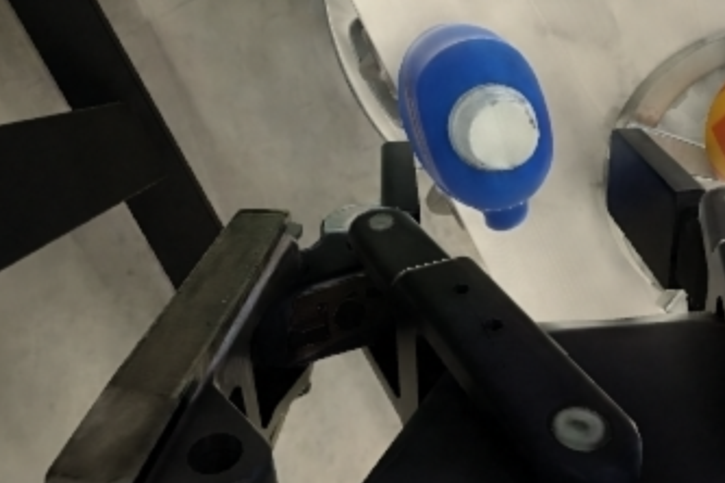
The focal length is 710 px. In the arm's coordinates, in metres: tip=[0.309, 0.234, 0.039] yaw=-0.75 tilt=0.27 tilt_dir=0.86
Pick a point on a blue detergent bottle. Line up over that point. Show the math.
Blue detergent bottle: at (458, 55)
Where the gripper would land: (496, 157)
Gap right in the image ≈ -0.005 m
Gap up in the image ≈ 0.028 m
Image right, in the arm's axes = (cos(yaw), sin(yaw)) = (cos(-0.75), sin(-0.75)) = (0.732, -0.682)
Image up, in the arm's axes = (-sin(yaw), cos(yaw)) = (0.682, 0.732)
Move = gap right × image right + gap up × image up = -0.005 × (0.732, -0.682) + 0.028 × (0.682, 0.732) = (0.015, 0.024) m
Goal = tip + move = (0.309, 0.234) + (0.015, 0.024) = (0.324, 0.258) m
Distance to move = √(0.015² + 0.024²) = 0.028 m
Lined up to begin with (within 0.02 m)? 0.028 ≥ 0.02, so no
